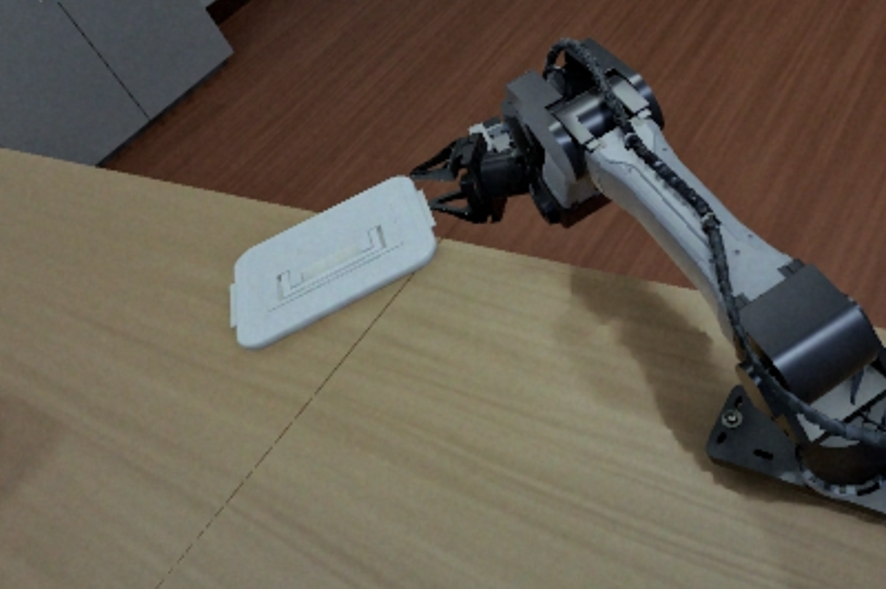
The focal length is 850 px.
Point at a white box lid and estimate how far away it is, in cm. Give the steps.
Pixel: (320, 277)
Opposite edges: (230, 312), (429, 212)
Size in the image = sqrt((429 - 230)**2 + (312 - 212)**2) = 223 px
True size ~ 26.0 cm
Distance = focal length * true size / size in the image = 850 * 26.0 / 223 = 99.1 cm
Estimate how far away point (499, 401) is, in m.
0.78
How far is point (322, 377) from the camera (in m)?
0.89
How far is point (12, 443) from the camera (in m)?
0.97
